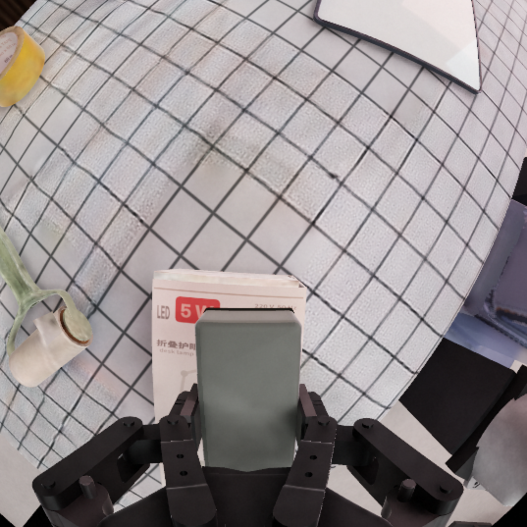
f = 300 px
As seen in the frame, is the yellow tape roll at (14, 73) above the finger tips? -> yes
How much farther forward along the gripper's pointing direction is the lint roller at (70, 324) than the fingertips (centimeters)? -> 7.7
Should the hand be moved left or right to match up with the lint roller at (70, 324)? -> left
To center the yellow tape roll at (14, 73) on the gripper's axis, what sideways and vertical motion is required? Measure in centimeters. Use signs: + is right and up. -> -26.4, 27.4
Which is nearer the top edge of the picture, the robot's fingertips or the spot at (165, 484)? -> the robot's fingertips
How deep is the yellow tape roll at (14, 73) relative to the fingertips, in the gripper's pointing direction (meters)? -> 0.072
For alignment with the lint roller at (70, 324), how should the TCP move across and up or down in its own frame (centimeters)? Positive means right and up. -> -16.0, 1.5
